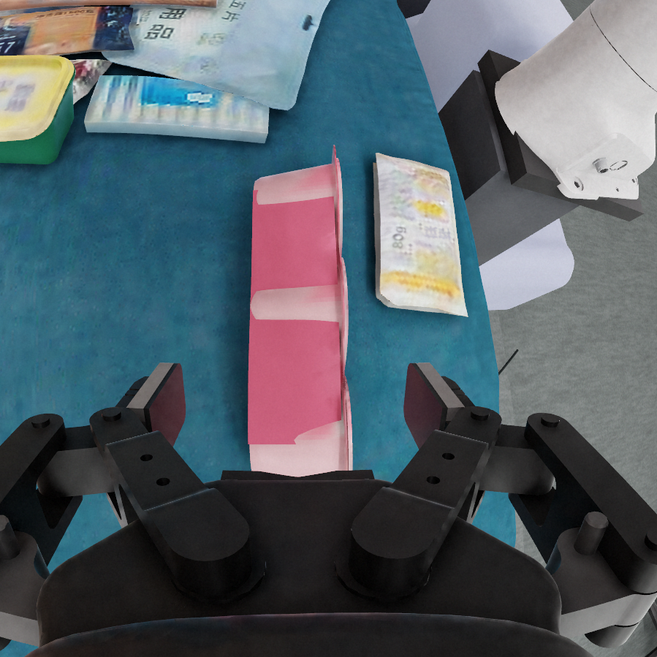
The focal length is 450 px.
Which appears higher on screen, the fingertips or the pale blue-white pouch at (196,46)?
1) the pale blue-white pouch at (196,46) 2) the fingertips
1) the pale blue-white pouch at (196,46)
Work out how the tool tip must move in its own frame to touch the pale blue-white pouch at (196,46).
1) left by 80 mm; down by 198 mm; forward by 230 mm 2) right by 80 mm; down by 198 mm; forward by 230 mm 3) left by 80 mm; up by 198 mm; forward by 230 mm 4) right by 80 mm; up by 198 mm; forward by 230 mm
3) left by 80 mm; up by 198 mm; forward by 230 mm
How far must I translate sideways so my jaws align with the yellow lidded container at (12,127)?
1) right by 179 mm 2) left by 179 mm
2) left by 179 mm
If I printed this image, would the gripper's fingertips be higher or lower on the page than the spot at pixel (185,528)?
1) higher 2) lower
1) higher
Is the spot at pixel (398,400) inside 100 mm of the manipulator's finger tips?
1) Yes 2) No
2) No
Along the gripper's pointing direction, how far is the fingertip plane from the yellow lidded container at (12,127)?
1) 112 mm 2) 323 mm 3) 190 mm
1) 112 mm
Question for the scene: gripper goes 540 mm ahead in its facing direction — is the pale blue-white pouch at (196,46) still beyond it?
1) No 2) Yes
1) No
